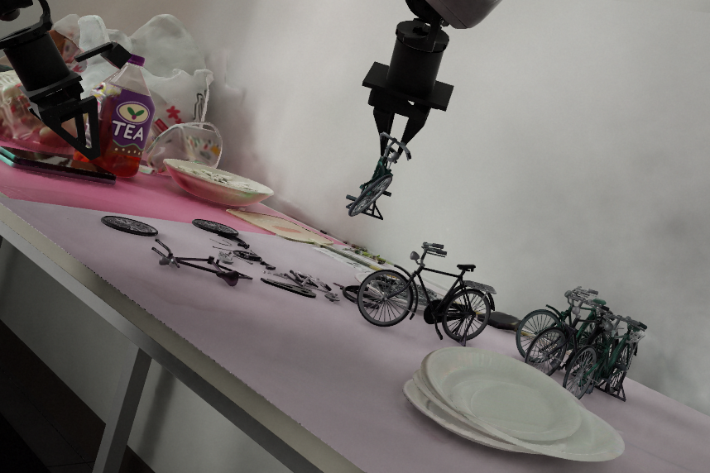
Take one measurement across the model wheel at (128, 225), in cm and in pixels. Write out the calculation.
Real size ≈ 6.9 cm
Opposite edges: (101, 219), (157, 233)
Apparent size = √((157 - 101)² + (233 - 219)²) = 58 px
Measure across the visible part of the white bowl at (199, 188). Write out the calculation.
Real size ≈ 17.3 cm
Opposite edges: (168, 171), (264, 199)
Apparent size = √((264 - 168)² + (199 - 171)²) = 100 px
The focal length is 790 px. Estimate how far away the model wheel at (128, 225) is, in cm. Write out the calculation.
Depth = focal length · real size / apparent size = 790 · 6.9 / 58 = 94.0 cm
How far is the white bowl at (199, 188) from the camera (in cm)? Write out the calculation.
Depth = focal length · real size / apparent size = 790 · 17.3 / 100 = 136.7 cm
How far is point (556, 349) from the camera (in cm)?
87.5
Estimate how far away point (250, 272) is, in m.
0.962
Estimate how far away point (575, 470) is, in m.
0.638
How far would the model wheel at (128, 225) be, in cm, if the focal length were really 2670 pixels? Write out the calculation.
Depth = focal length · real size / apparent size = 2670 · 6.9 / 58 = 317.6 cm
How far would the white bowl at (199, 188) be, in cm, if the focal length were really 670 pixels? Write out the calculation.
Depth = focal length · real size / apparent size = 670 · 17.3 / 100 = 115.9 cm
